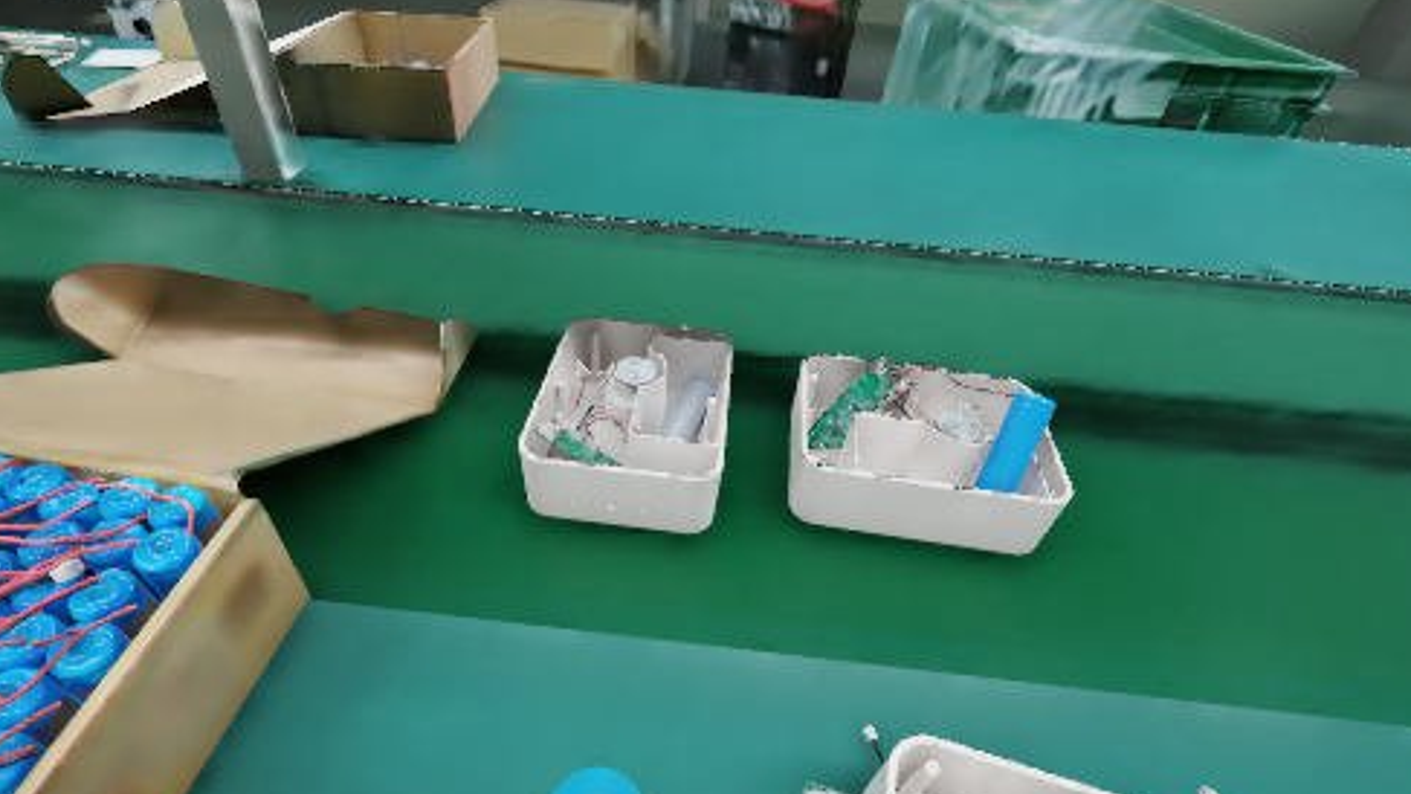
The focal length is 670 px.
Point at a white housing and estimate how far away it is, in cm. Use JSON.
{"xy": [630, 473], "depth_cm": 30.1}
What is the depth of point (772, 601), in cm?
30.5
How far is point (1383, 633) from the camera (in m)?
0.311
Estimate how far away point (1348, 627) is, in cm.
31.3
